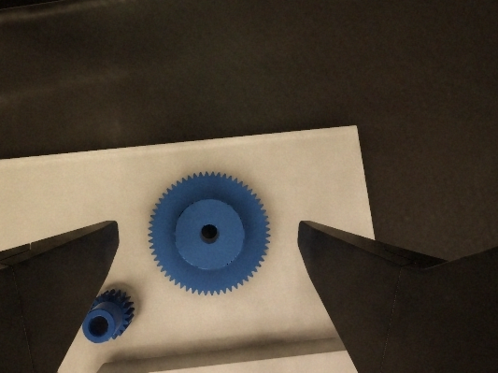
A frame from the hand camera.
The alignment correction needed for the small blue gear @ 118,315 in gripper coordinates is 4.3 centimetres left and 4.5 centimetres down.
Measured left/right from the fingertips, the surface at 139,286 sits 3.7 centimetres left.
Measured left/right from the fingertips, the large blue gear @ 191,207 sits 0.8 centimetres left.
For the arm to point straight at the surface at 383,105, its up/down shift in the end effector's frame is 5.2 centimetres up.
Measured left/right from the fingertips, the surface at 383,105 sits 10.4 centimetres right.
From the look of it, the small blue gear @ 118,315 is 12.9 centimetres from the camera.
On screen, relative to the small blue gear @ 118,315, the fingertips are higher.
